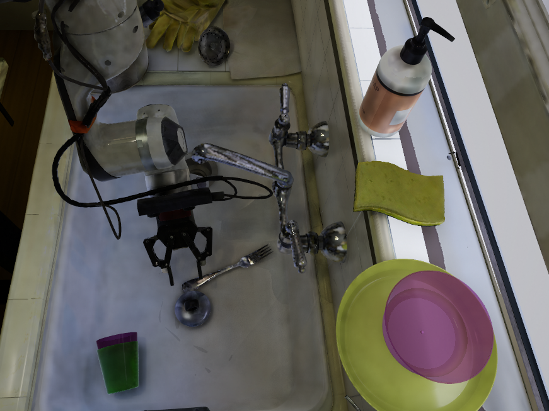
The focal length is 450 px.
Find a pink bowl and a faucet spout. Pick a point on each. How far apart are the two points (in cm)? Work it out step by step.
Pink bowl: pixel (425, 313), depth: about 53.9 cm
Faucet spout: pixel (258, 166), depth: about 72.5 cm
Gap in the image plane: about 27.6 cm
Depth gap = 72.5 - 53.9 = 18.6 cm
Straight-line distance = sqrt(gap in the image plane^2 + depth gap^2) = sqrt(27.6^2 + 18.6^2) = 33.3 cm
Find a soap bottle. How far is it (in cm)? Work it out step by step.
Pixel: (381, 94)
Opposite edges: (370, 82), (415, 102)
Size in pixels = sqrt((415 - 370)^2 + (102 - 82)^2) = 49 px
Real size: about 6.5 cm
Distance = focal length * real size / size in pixels = 450 * 6.5 / 49 = 59.7 cm
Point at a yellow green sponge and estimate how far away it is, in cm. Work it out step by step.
Pixel: (394, 182)
Opposite edges: (355, 183), (444, 203)
Size in pixels = sqrt((444 - 355)^2 + (203 - 183)^2) = 91 px
Real size: about 11.9 cm
Distance = focal length * real size / size in pixels = 450 * 11.9 / 91 = 58.8 cm
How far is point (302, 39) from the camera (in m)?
1.03
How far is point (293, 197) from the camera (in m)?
0.99
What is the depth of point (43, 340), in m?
0.77
